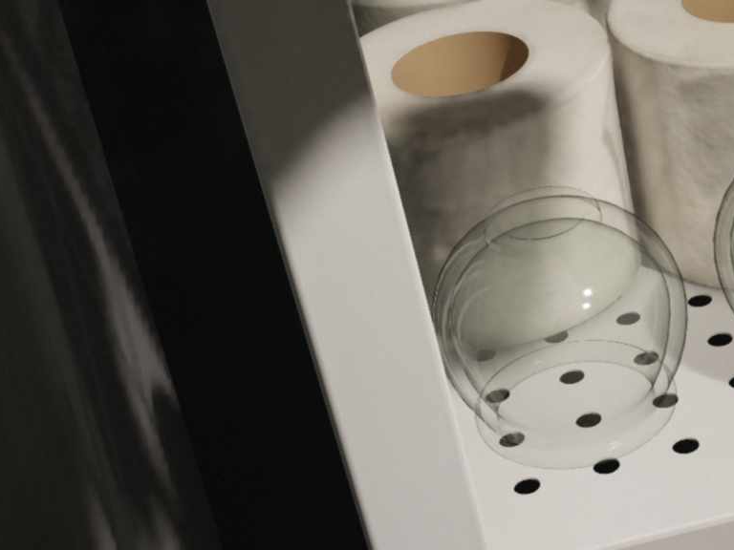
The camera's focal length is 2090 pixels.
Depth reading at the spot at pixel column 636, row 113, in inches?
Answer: 27.4
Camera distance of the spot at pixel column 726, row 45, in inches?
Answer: 26.3
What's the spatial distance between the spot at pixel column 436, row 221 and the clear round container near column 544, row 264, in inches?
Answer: 2.9
